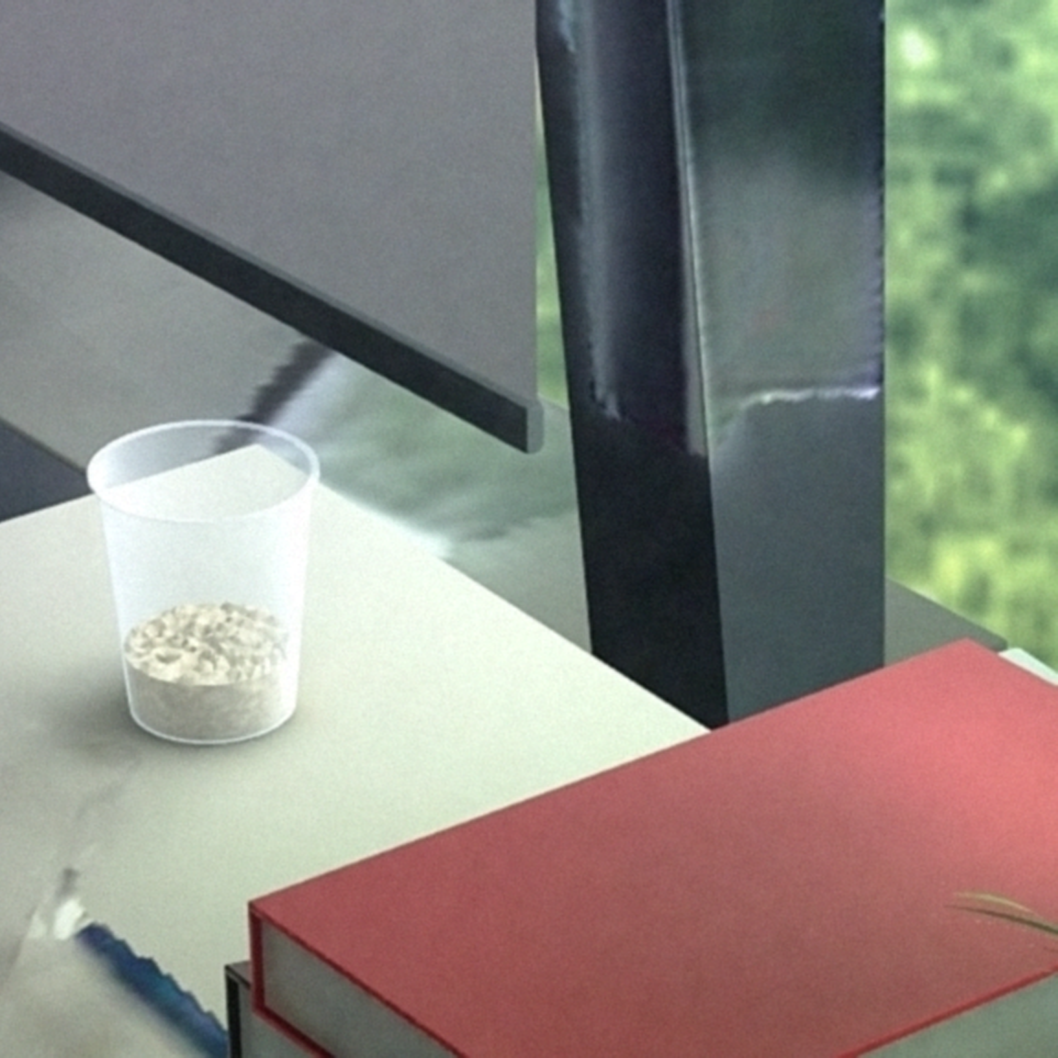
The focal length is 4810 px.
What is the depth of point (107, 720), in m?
1.672
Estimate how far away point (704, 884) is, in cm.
136.6
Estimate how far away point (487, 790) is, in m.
1.622
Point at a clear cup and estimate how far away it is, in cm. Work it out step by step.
Position in the image: (210, 555)
Edges: (203, 421), (203, 743)
Size in pixels = 743 - 421 = 322 px
True size ≈ 11.3 cm
Depth = focal length * true size / size in pixels = 4810 * 11.3 / 322 = 168.8 cm
